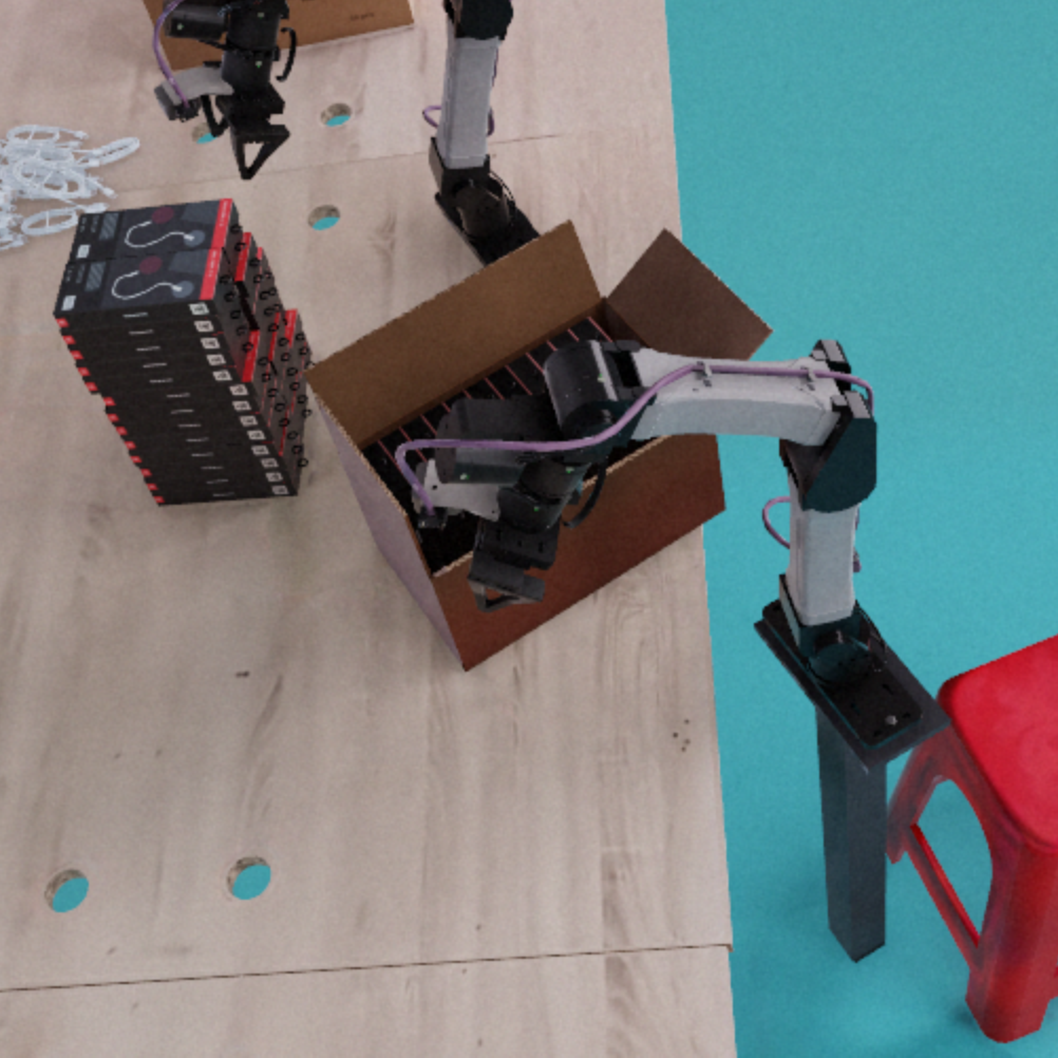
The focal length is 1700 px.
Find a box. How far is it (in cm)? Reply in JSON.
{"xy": [131, 284], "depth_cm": 185.1}
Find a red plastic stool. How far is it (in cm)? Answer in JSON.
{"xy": [1040, 748], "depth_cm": 202.6}
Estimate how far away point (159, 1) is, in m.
2.547
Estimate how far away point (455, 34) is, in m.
1.977
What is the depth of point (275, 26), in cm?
191.4
